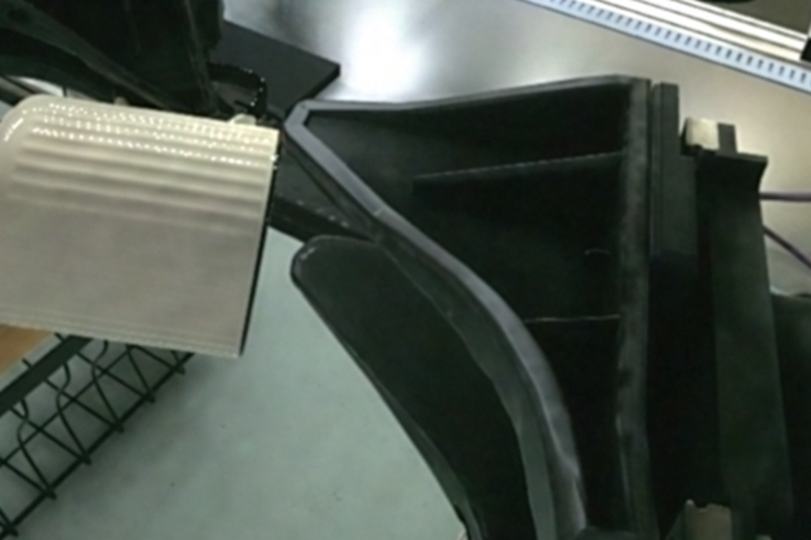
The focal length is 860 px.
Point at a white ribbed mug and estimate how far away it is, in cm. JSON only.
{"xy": [67, 187], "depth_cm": 28.4}
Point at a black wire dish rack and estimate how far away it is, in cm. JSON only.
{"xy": [12, 344], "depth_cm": 37.1}
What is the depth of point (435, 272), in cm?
15.4
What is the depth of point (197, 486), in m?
0.536
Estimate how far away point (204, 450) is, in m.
0.555
